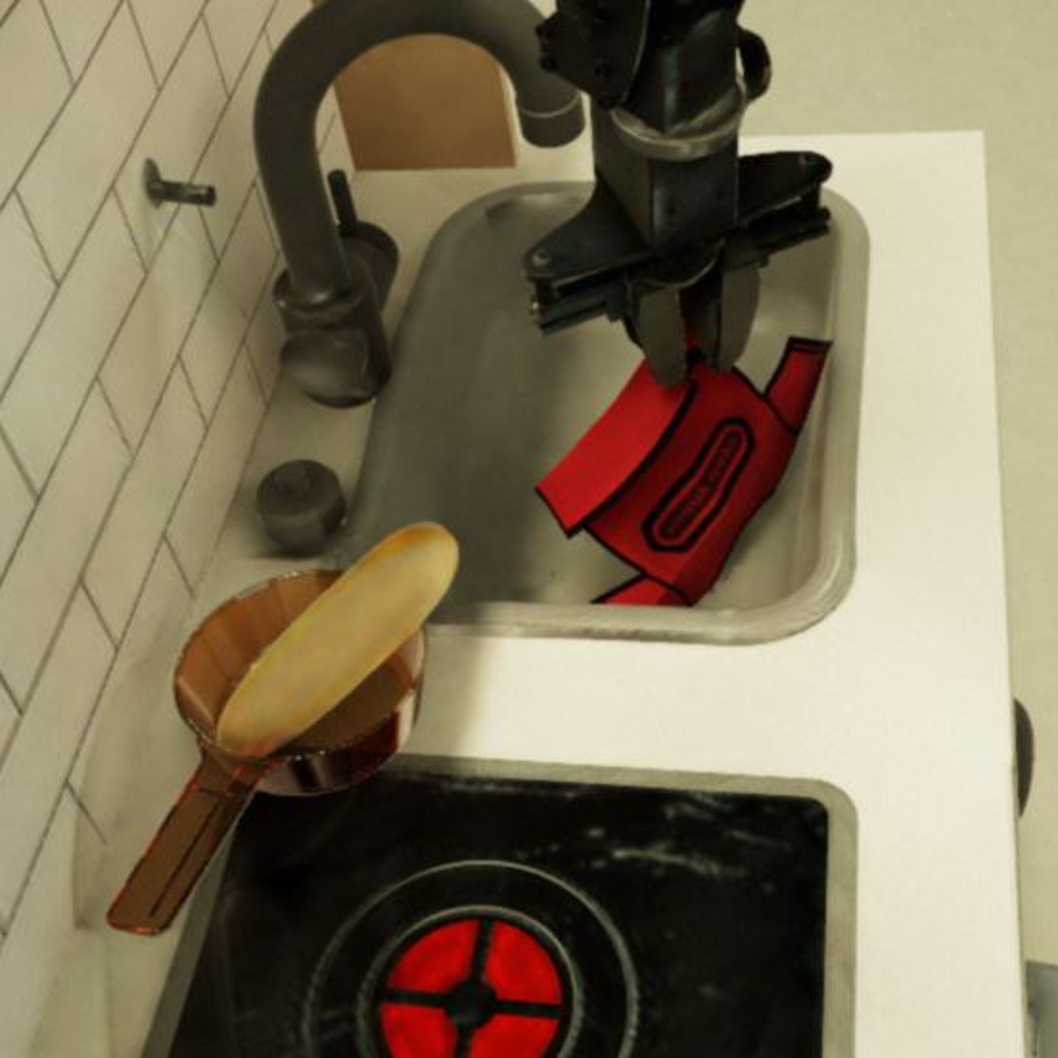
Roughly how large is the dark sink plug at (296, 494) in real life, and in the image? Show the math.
Real size ≈ 3.1 cm
Edge pixels: (286, 461), (313, 544)
Size in the image = sqrt((313 - 286)^2 + (544 - 461)^2) = 87 px
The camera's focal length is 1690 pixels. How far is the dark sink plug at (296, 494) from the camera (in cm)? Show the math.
Depth = focal length * real size / size in the image = 1690 * 3.1 / 87 = 60.2 cm
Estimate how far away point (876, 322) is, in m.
0.65
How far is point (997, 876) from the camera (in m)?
0.48
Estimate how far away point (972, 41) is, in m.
1.94
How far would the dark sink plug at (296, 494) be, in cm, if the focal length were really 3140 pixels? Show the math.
Depth = focal length * real size / size in the image = 3140 * 3.1 / 87 = 111.9 cm
